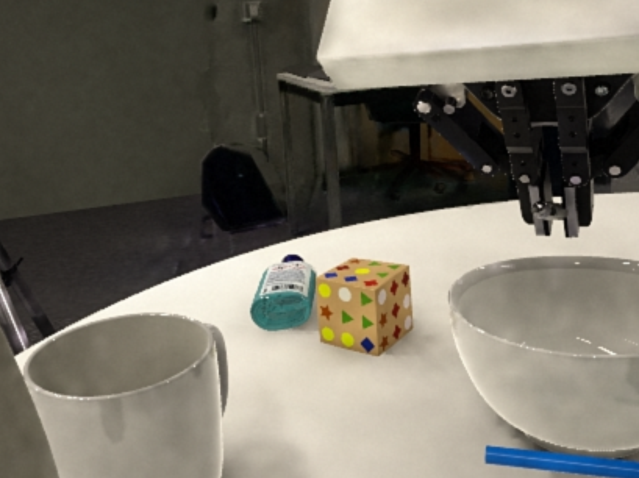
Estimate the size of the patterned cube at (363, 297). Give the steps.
Real size: about 7.7 cm
Edge pixels: (361, 259), (367, 354)
Size in pixels = sqrt((367 - 361)^2 + (354 - 259)^2) = 95 px
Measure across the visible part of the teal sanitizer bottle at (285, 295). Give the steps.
Real size: about 4.7 cm
Edge pixels: (257, 290), (313, 301)
Size in pixels = sqrt((313 - 257)^2 + (301 - 290)^2) = 57 px
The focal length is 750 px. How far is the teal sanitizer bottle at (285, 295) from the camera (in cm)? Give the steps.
Distance = focal length * real size / size in pixels = 750 * 4.7 / 57 = 61.8 cm
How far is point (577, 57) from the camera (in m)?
0.230
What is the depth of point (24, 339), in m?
0.882
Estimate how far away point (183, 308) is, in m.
0.674
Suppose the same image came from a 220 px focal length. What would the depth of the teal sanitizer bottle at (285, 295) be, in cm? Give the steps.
Distance = focal length * real size / size in pixels = 220 * 4.7 / 57 = 18.1 cm
